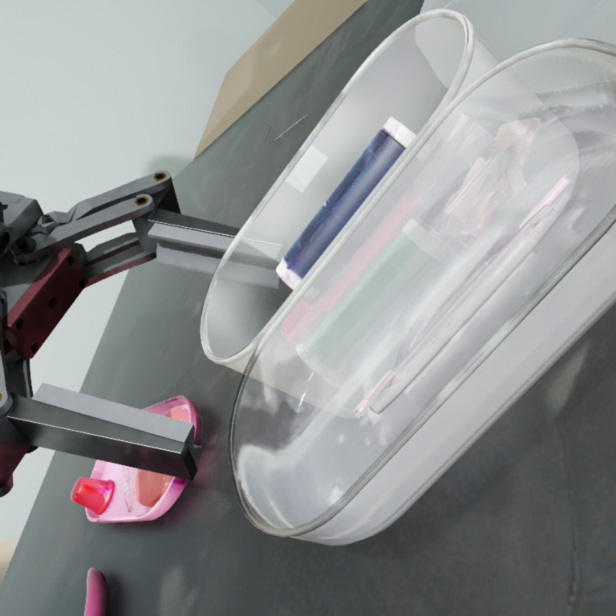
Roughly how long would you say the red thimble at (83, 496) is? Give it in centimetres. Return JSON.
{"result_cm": 2.3}
